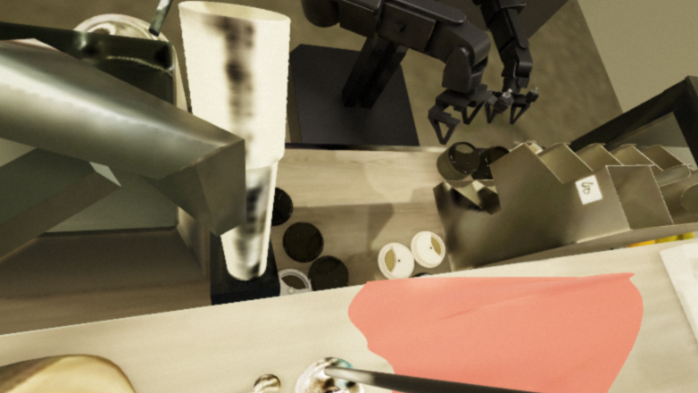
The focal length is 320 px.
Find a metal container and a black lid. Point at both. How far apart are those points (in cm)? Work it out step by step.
Metal container: pixel (536, 223), depth ≈ 59.0 cm
Black lid: pixel (304, 241), depth ≈ 71.3 cm
Gap in the image plane ≈ 43.6 cm
Depth gap = 71.3 − 59.0 = 12.3 cm
Distance = √(gap in the image plane² + depth gap²) = √(43.6² + 12.3²) = 45.3 cm
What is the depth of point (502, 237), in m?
0.67
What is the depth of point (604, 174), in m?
0.48
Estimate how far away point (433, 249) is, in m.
0.81
